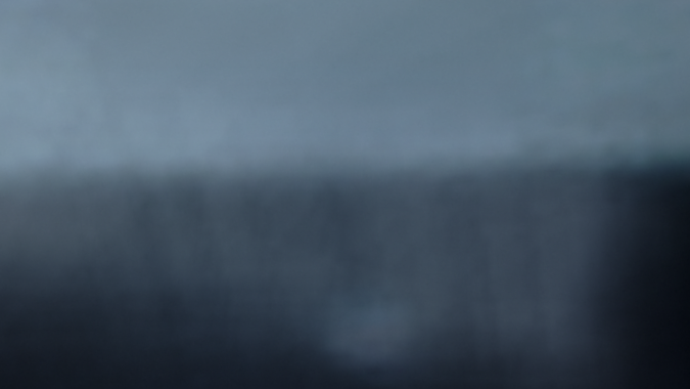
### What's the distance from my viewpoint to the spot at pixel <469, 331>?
Estimated at 79 mm.

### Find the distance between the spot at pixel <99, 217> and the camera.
Its depth is about 75 mm.

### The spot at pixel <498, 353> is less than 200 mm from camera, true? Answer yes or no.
yes

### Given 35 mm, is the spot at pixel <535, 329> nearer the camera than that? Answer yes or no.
no

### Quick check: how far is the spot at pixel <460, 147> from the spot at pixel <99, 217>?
22 mm or so.

